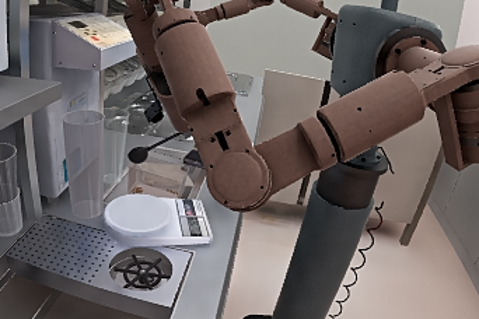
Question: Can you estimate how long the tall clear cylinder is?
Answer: About 0.230 m.

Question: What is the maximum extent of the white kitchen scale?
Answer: Roughly 0.221 m at its longest.

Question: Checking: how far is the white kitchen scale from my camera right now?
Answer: 0.727 m.

